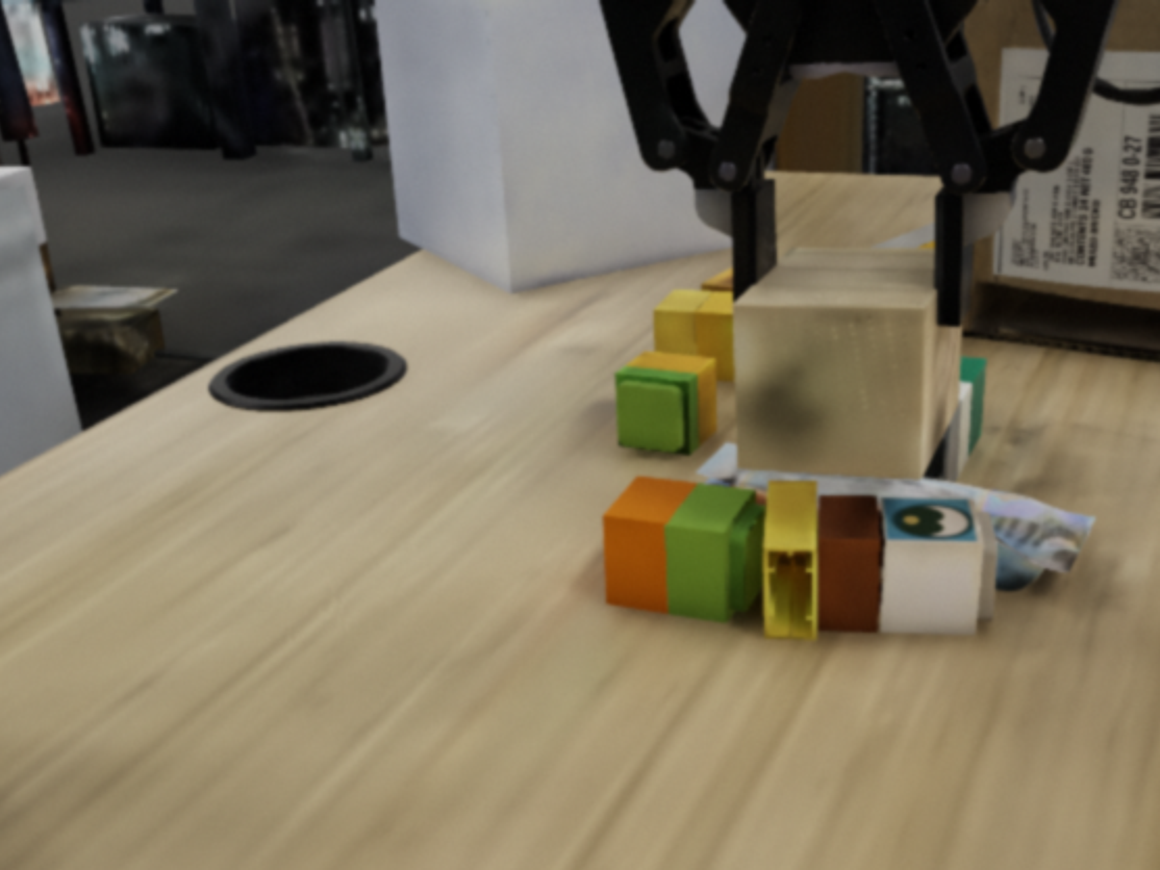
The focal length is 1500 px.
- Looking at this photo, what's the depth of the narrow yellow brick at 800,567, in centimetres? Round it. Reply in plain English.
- It's about 50cm away.
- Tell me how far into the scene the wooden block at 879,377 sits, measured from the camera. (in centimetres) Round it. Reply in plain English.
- The wooden block at 879,377 sits about 42cm away.
